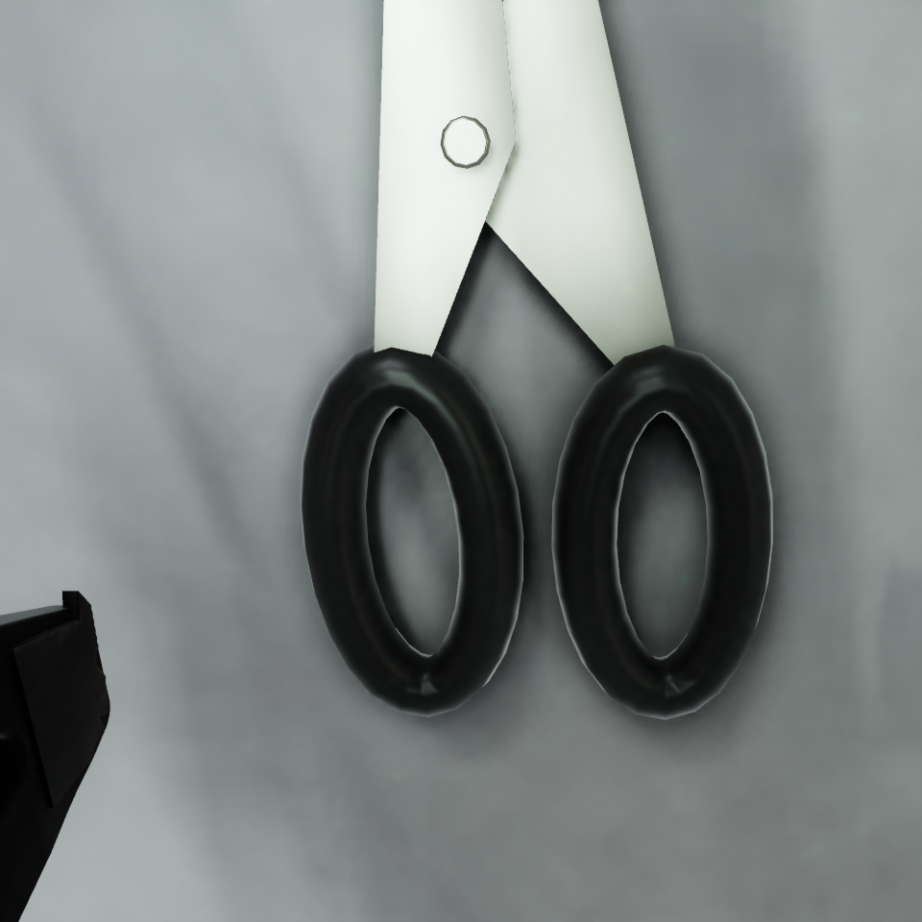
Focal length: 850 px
(1) left/right + up/down from the gripper axis to the scissors near (519,128)
Roughly is fine.
Solution: left: 0 cm, up: 5 cm
(2) What planar move lines the claw up with point (810,205), no forward motion? Roughly is fine.
Solution: right: 4 cm, up: 4 cm
(3) The scissors near (519,128): still ahead of the fingertips after they advance 2 cm in the direction they face? (Y/N)
Solution: Y
(4) To get the tool pointing straight at point (806,675), which way do I go and by how much? Roughly is fine.
Solution: right: 4 cm, down: 3 cm
(5) Still short of point (810,205) after the jaws advance 2.3 cm straight ahead? (Y/N)
Solution: Y
(6) Fingertips to point (914,557): how far? Roughly is fine.
Solution: 7 cm
(7) Give the along-axis distance from the fingertip plane to point (806,675). Roughly is fine.
Solution: 4 cm
